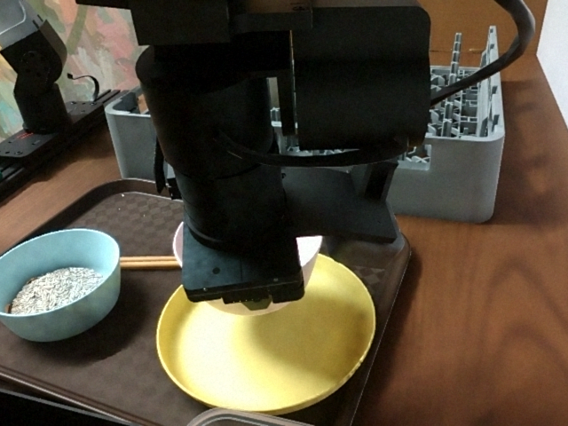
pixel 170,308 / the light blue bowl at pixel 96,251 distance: 4.7 in
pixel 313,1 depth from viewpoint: 8.3 in
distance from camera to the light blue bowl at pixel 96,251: 20.4 in
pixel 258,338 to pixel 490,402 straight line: 7.6 in
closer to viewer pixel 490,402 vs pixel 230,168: Pixel 230,168
